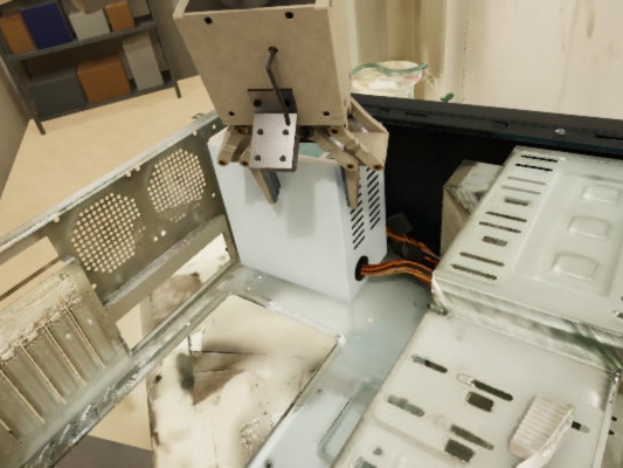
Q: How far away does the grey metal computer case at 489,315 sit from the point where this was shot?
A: 245 mm or so.
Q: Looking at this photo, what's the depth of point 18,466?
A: 357 mm from the camera.
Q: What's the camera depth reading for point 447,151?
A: Maybe 416 mm.
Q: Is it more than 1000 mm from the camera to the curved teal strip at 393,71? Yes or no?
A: no
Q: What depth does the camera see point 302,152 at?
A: 391 mm or so.
